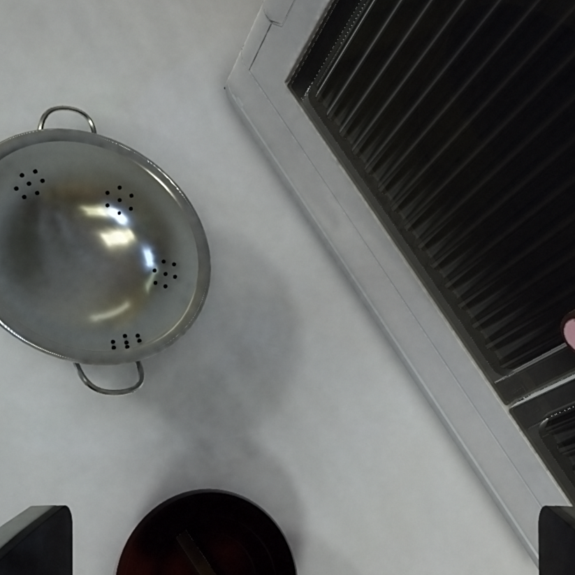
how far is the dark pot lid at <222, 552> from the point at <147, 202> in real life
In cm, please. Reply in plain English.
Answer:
It comes to 15.1cm.
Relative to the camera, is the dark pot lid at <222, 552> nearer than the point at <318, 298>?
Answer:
yep
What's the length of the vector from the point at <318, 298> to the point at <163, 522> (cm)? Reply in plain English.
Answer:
It comes to 16.1cm.
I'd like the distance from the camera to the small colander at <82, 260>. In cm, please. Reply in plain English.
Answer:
Approximately 31.4cm.
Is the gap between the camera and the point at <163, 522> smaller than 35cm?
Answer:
yep
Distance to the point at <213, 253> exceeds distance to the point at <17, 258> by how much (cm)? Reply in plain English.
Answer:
I'd say 7.4cm.
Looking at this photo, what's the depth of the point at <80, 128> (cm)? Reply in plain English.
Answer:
Its depth is about 37.4cm.
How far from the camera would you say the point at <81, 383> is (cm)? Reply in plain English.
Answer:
I'd say 31.7cm.
